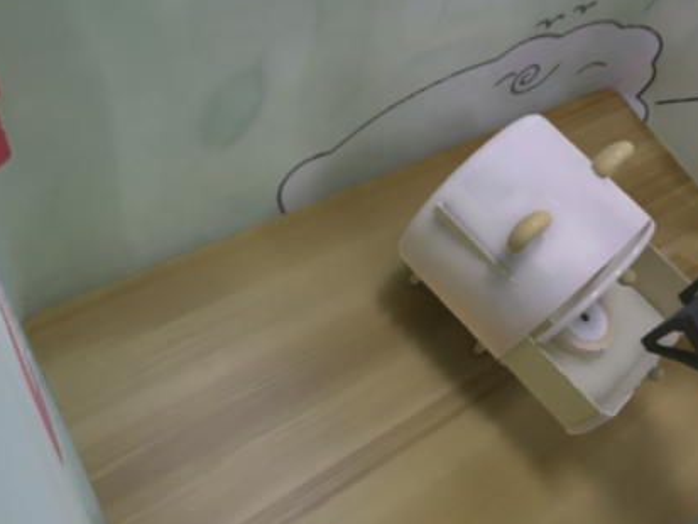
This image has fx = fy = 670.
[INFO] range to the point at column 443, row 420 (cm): 78
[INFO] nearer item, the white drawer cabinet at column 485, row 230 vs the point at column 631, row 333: white drawer cabinet at column 485, row 230
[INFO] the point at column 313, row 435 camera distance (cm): 73
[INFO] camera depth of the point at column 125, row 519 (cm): 65
